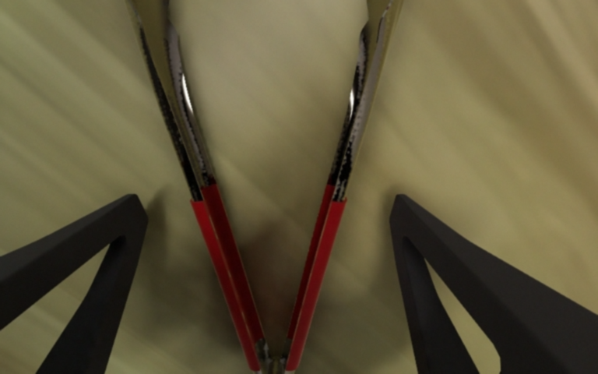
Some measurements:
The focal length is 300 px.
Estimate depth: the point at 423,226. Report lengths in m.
0.084m
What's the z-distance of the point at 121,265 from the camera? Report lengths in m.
0.097m
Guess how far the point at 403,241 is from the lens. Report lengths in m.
0.100m
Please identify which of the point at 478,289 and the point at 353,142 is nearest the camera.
the point at 478,289
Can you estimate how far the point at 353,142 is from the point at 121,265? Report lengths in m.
0.087m
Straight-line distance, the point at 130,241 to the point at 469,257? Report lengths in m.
0.103m
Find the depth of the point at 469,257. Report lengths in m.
0.067m
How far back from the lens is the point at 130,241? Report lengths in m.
0.102m
